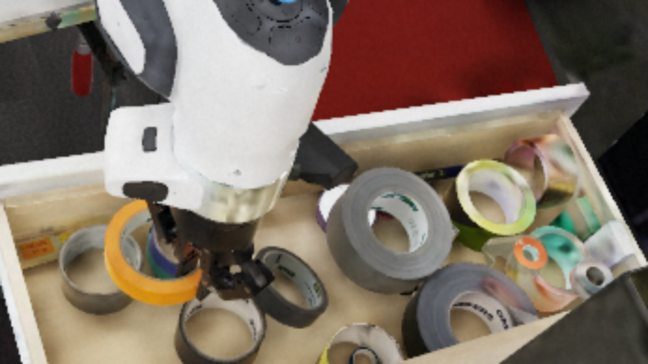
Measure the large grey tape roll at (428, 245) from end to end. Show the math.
Real size: about 14.8 cm
Endpoints: (345, 274), (431, 188)
Size in the image = sqrt((431 - 345)^2 + (274 - 188)^2) = 122 px
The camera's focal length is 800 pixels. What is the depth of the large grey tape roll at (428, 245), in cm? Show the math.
Distance = focal length * real size / size in the image = 800 * 14.8 / 122 = 97.0 cm
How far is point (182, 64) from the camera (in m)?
0.485
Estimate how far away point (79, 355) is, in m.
0.795
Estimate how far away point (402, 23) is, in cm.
215.1
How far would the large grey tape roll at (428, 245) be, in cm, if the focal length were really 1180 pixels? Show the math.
Distance = focal length * real size / size in the image = 1180 * 14.8 / 122 = 143.1 cm
